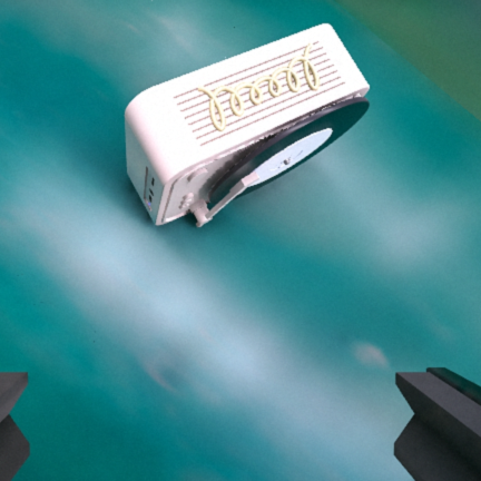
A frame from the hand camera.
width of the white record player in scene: 13.5 cm.
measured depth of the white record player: 16.3 cm.
